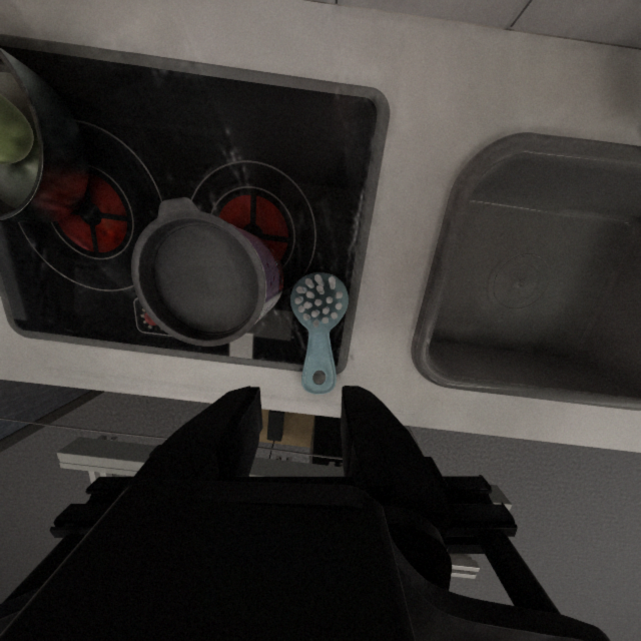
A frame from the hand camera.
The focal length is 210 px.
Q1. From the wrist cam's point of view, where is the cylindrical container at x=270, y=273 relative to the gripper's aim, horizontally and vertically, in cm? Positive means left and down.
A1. 1.9, -5.4

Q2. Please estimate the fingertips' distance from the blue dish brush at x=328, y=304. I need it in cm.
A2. 7.3

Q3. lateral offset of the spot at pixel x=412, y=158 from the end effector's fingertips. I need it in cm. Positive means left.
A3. -6.9

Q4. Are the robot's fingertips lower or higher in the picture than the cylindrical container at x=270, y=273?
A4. lower

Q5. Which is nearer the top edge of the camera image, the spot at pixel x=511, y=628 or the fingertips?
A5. the fingertips

